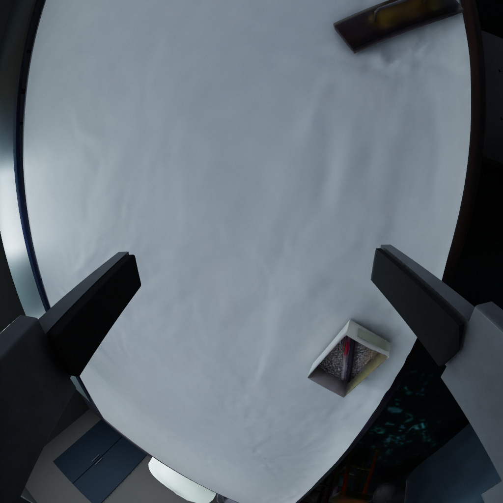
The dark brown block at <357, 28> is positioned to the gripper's right.
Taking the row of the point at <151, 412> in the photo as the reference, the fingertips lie above it.
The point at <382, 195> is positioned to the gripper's right.
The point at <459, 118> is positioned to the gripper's right.
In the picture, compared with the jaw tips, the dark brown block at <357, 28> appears higher.
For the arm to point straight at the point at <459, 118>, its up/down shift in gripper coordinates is 0.127 m up.
